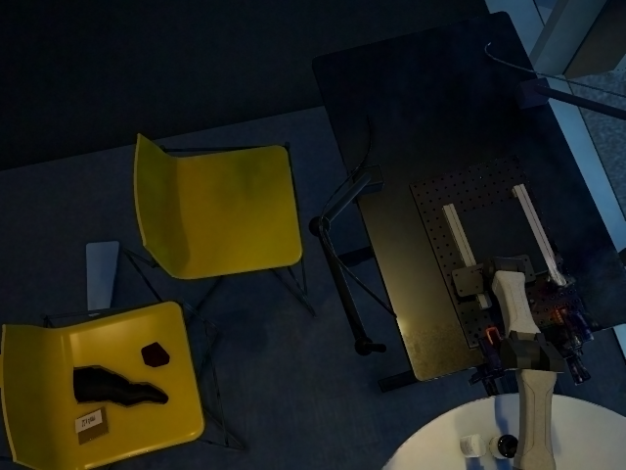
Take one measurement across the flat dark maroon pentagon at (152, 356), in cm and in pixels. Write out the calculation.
Real size ≈ 6.7 cm
Edges: (143, 360), (165, 351)
Apparent size = √((165 − 143)² + (360 − 351)²) = 24 px
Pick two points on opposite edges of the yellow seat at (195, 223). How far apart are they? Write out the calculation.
Real size ≈ 49.3 cm
Edges: (138, 220), (300, 230)
Apparent size = √((300 − 138)² + (230 − 220)²) = 162 px
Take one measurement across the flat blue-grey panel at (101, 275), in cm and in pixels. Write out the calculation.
Real size ≈ 11.5 cm
Edges: (87, 275), (115, 275)
Apparent size = 115 − 87 = 28 px
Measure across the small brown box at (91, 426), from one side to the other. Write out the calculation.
Real size ≈ 7.4 cm
Edges: (86, 414), (97, 437)
Apparent size = √((97 − 86)² + (437 − 414)²) = 25 px
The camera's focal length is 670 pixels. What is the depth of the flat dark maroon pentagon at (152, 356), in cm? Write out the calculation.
Distance = focal length × real size ÷ apparent size = 670 × 6.7 ÷ 24 = 187.0 cm
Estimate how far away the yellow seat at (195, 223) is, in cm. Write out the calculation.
Distance = focal length × real size ÷ apparent size = 670 × 49.3 ÷ 162 = 203.9 cm
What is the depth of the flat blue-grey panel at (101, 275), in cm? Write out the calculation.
Distance = focal length × real size ÷ apparent size = 670 × 11.5 ÷ 28 = 275.2 cm
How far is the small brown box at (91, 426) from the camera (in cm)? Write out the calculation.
Distance = focal length × real size ÷ apparent size = 670 × 7.4 ÷ 25 = 198.3 cm
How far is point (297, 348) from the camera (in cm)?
269.2
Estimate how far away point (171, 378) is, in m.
1.95
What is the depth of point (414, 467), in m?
1.53
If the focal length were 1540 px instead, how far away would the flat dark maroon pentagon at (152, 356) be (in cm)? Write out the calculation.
Distance = focal length × real size ÷ apparent size = 1540 × 6.7 ÷ 24 = 429.9 cm
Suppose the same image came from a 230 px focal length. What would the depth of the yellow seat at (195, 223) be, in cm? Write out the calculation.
Distance = focal length × real size ÷ apparent size = 230 × 49.3 ÷ 162 = 70.0 cm
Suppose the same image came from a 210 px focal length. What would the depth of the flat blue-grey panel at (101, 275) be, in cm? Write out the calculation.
Distance = focal length × real size ÷ apparent size = 210 × 11.5 ÷ 28 = 86.2 cm
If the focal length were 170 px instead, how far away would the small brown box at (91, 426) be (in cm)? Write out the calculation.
Distance = focal length × real size ÷ apparent size = 170 × 7.4 ÷ 25 = 50.3 cm
